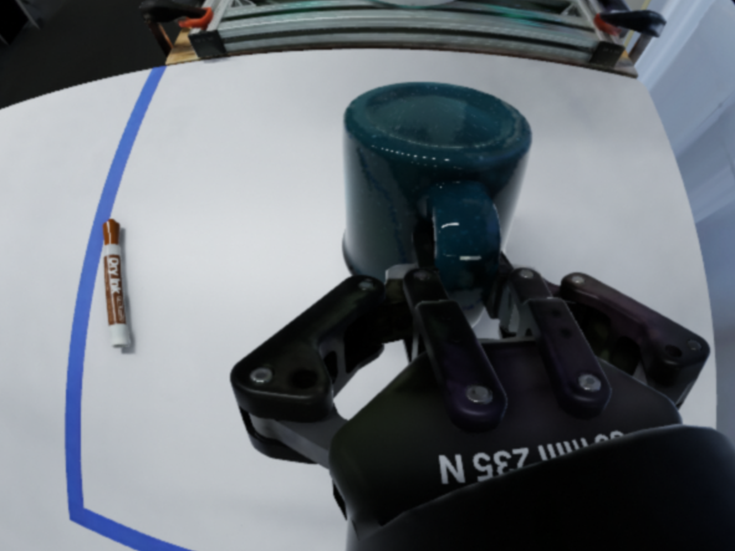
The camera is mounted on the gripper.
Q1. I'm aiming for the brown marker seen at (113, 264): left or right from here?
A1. Left

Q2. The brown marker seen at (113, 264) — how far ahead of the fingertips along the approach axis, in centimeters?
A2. 8.6 centimeters

